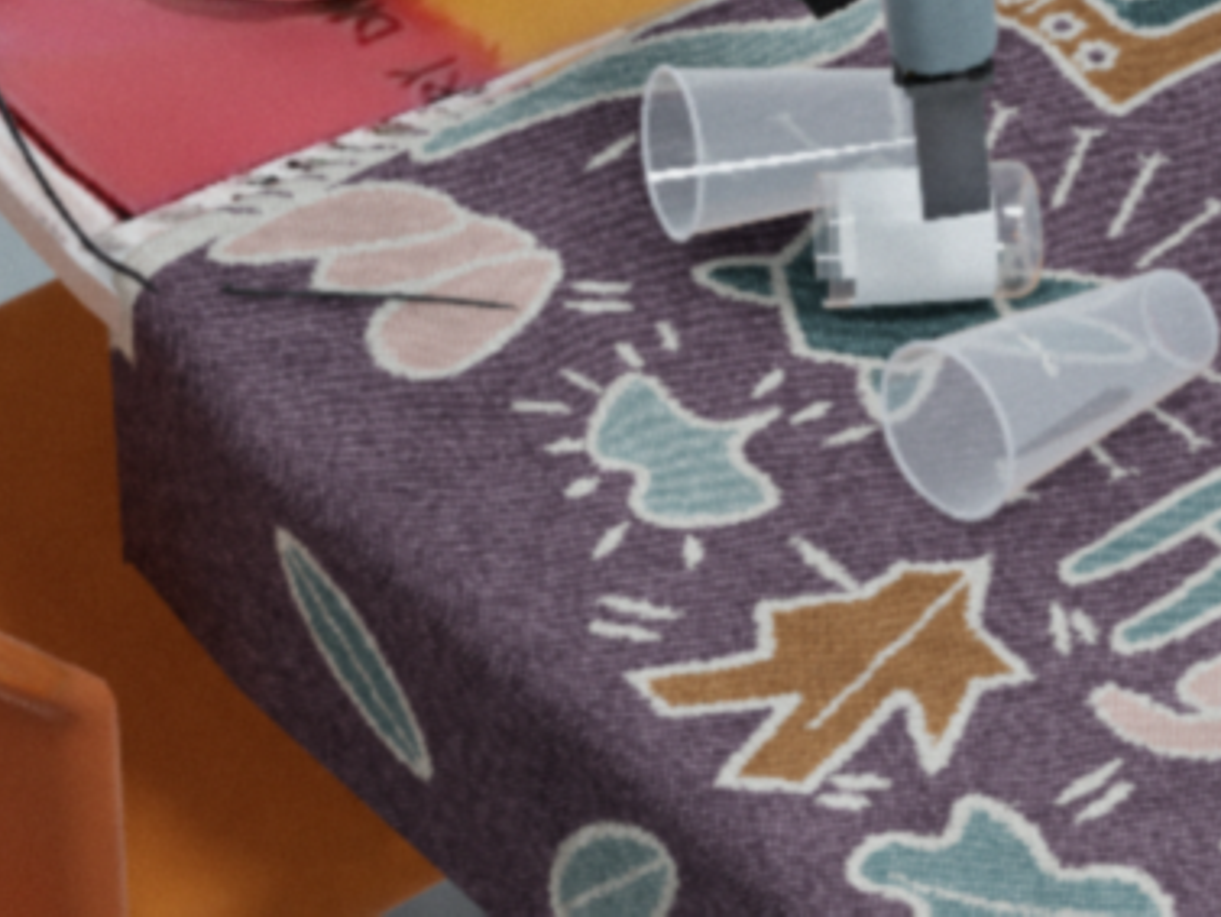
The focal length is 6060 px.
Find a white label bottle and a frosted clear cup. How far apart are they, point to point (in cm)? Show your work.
White label bottle: pixel (869, 215), depth ≈ 264.8 cm
Frosted clear cup: pixel (957, 429), depth ≈ 260.4 cm
Difference in the image plane ≈ 9.8 cm
Depth difference = 264.8 - 260.4 = 4.4 cm
Total distance = √(difference in the image plane² + depth difference²) = √(9.8² + 4.4²) = 10.7 cm
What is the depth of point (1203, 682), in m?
2.492
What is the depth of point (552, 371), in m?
2.644
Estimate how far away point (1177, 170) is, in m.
2.758
